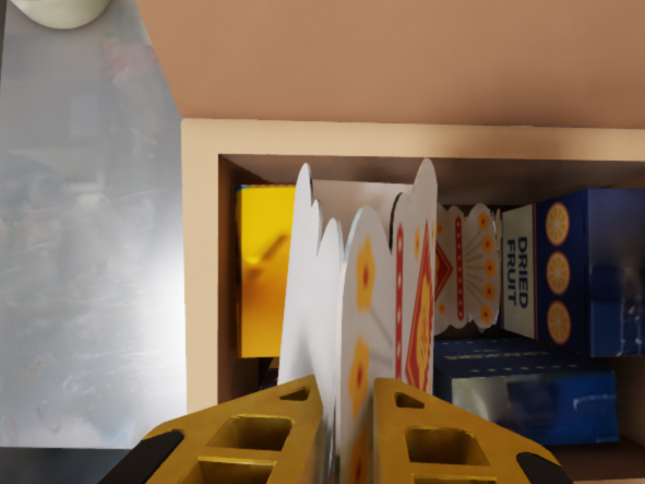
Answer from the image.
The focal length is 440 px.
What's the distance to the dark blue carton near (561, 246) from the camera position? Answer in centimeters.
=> 30.8
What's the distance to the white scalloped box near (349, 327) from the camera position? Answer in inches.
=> 2.8
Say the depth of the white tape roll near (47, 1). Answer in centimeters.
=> 42.0
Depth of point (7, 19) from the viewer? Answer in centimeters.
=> 46.3
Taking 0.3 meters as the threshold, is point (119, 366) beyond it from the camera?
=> yes
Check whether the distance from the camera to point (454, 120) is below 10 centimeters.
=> no
